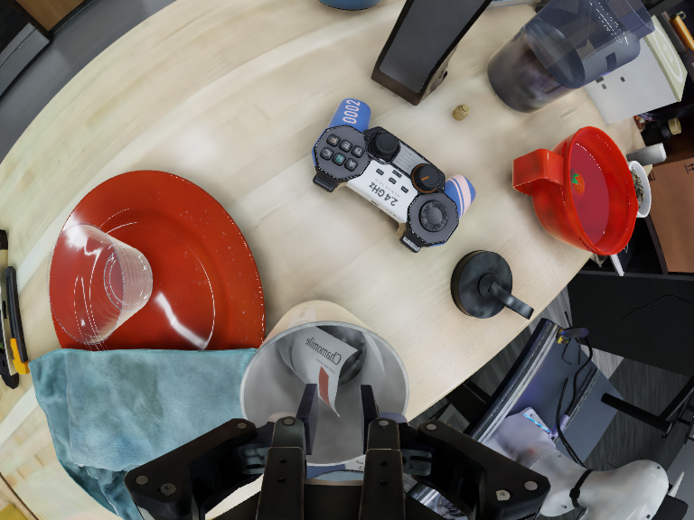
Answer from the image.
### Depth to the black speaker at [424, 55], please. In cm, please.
20.4

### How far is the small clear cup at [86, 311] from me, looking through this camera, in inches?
7.5

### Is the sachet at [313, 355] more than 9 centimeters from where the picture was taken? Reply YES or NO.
YES

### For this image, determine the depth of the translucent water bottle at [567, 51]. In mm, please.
168

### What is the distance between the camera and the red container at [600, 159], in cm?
26.0

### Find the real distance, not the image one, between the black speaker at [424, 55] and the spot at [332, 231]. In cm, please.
17.8

